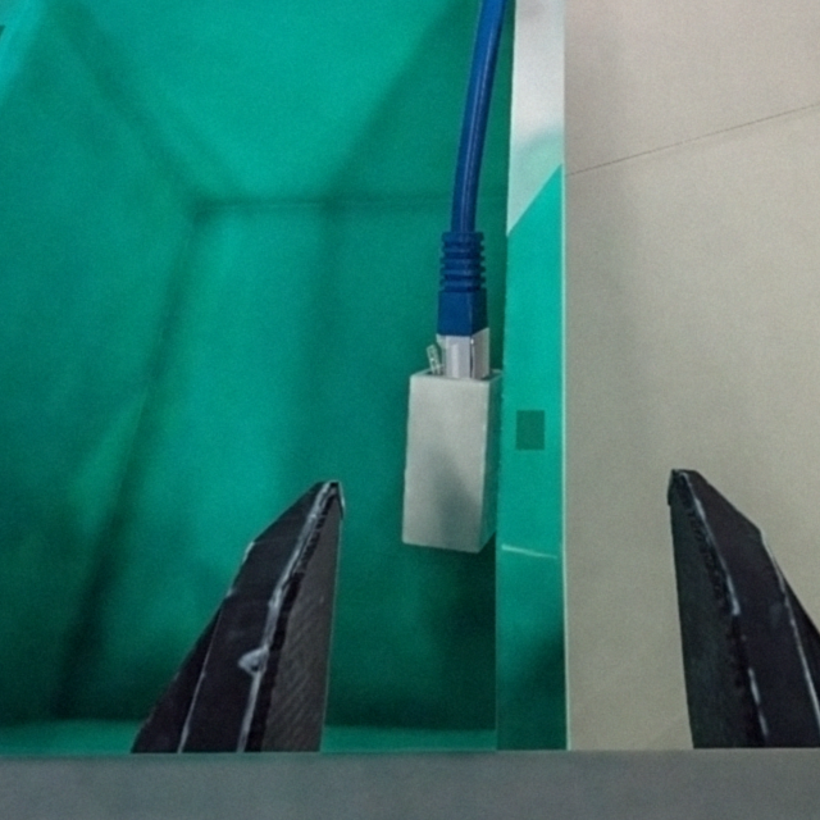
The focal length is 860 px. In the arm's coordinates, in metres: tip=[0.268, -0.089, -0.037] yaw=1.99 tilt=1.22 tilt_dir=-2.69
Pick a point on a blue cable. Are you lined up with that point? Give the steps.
Blue cable: at (472, 352)
Going straight down, the gripper lands at: (516, 537)
Offset right in the picture ~ -0.009 m
Offset up in the picture ~ 0.038 m
Picture right, in the arm's axes = (cos(yaw), sin(yaw)) = (cos(1.99), sin(1.99)) = (-0.407, 0.913)
Picture up, in the arm's axes = (-sin(yaw), cos(yaw)) = (-0.913, -0.407)
Move = offset right * picture right + offset up * picture up = -0.009 * (-0.407, 0.913) + 0.038 * (-0.913, -0.407) = (-0.031, -0.024) m
New position = tip + move = (0.268, -0.089) + (-0.031, -0.024) = (0.237, -0.113) m
Length of the move = sqrt((-0.031)**2 + (-0.024)**2) = 0.039 m
Lined up (within 0.02 m)? 0.039 >= 0.02, so no
